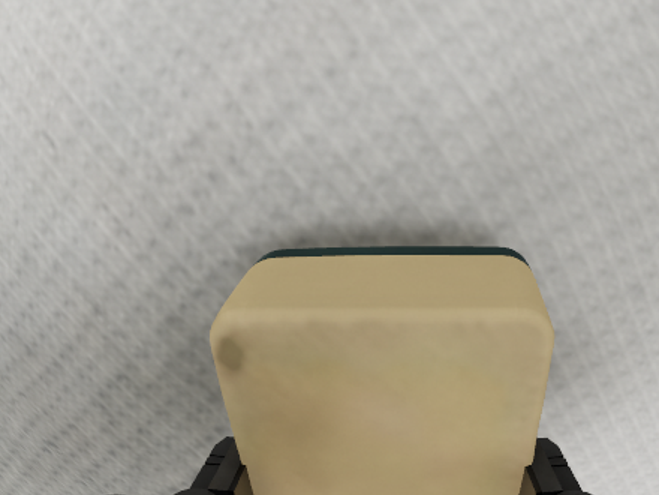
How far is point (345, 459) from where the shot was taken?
11.7cm

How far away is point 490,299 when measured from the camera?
0.102 metres

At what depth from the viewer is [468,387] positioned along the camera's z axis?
0.106 m

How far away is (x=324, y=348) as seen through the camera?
105mm

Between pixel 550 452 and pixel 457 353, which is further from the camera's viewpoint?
pixel 550 452

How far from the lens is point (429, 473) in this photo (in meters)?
0.116

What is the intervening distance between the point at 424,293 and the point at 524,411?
0.119 feet

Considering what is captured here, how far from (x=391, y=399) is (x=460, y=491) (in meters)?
0.035

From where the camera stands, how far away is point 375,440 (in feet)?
0.373

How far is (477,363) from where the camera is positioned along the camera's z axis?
103mm

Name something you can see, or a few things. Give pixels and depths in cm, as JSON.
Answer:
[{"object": "yellow sponge", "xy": [352, 486], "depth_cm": 12.1}]

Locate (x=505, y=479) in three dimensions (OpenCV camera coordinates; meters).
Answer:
(0.042, 0.057, 0.115)

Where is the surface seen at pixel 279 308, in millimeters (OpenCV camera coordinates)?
(-10, 12, 104)

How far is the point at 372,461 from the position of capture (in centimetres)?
11.6

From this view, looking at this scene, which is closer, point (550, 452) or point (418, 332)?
point (418, 332)

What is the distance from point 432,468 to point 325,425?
28mm

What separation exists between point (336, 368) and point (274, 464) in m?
0.034
